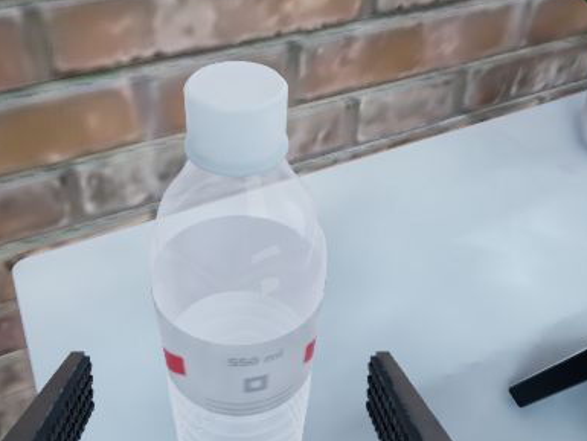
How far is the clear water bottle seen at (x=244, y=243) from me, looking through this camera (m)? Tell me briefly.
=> Maybe 0.173m.
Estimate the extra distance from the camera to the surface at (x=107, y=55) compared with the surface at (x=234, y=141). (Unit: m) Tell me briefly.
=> 0.200m, approximately.
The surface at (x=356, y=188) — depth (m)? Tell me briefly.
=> Around 0.501m.
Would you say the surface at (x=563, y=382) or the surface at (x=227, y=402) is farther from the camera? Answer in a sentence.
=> The surface at (x=563, y=382), it's more distant.
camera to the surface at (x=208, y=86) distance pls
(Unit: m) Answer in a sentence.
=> That's 0.160m.
